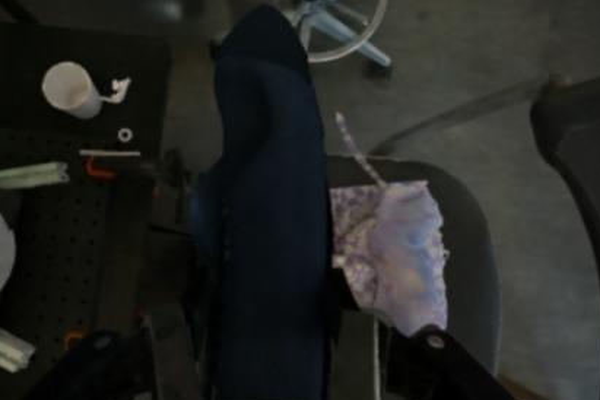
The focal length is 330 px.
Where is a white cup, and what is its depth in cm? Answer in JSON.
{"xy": [66, 81], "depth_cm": 43.4}
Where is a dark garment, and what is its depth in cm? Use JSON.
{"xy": [266, 234], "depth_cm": 13.2}
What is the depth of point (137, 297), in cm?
44.5
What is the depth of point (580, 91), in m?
0.31
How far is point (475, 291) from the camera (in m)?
0.55
